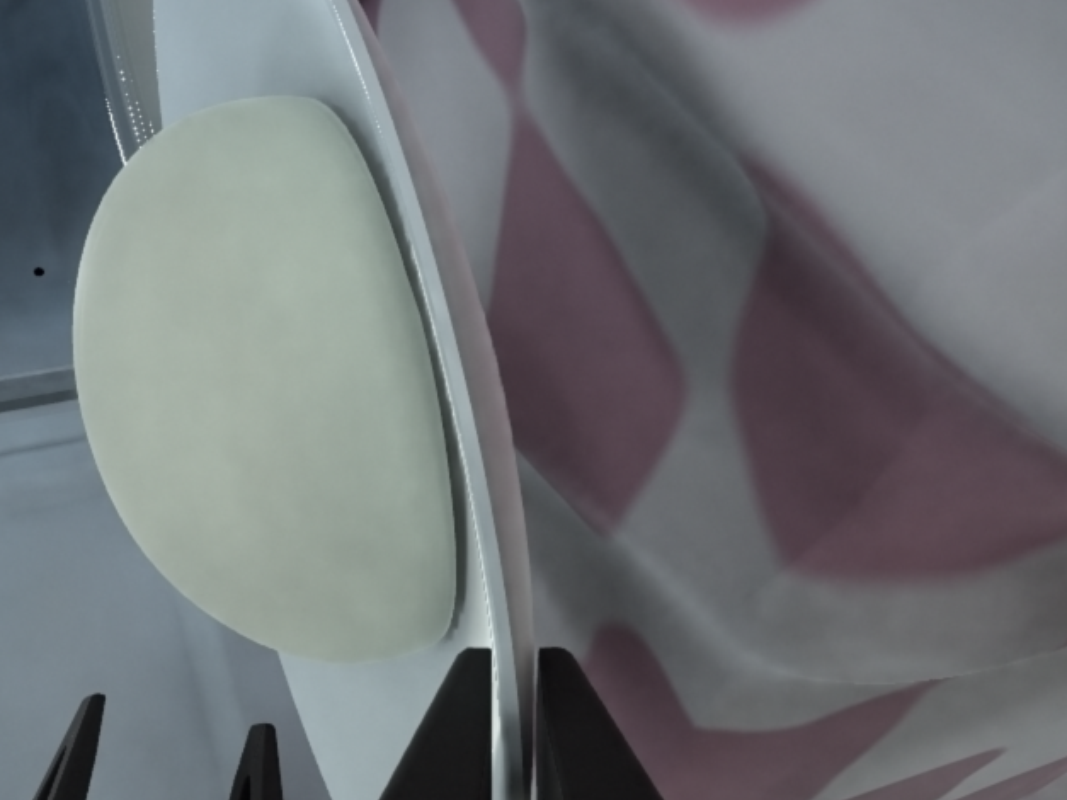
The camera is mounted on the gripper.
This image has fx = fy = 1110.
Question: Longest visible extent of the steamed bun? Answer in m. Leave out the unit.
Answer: 0.070

